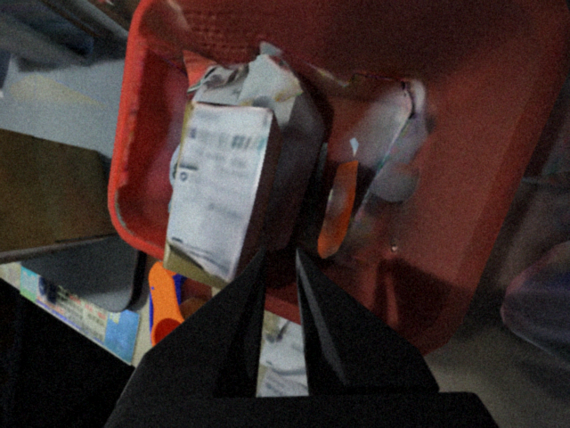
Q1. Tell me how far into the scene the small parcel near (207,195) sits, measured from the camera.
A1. 5.8 inches

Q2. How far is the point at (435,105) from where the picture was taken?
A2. 7.7 inches

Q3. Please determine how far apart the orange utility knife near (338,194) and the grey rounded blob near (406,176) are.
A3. 2.9 inches

